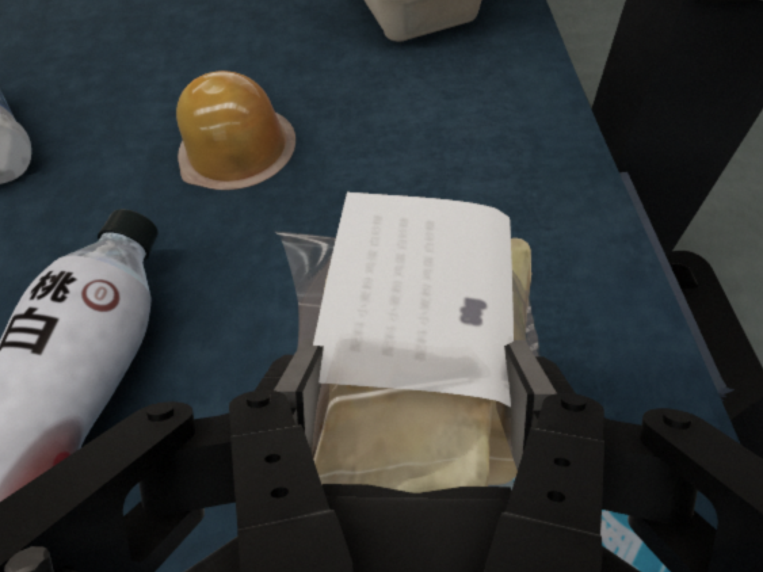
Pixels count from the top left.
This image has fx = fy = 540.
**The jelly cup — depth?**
Maybe 0.387 m.

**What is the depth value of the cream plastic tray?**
It's about 0.466 m away.

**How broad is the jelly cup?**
roughly 0.087 m

